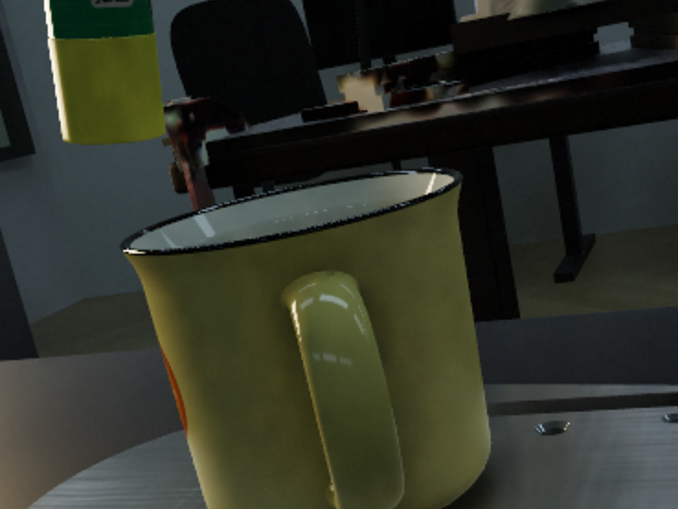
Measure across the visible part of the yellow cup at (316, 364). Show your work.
Real size: about 8.2 cm
Endpoints: (174, 393), (475, 333)
Size in pixels = sqrt((475 - 174)^2 + (393 - 333)^2) = 307 px
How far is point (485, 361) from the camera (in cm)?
47.1
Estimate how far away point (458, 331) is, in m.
0.275
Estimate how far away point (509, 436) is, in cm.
32.6
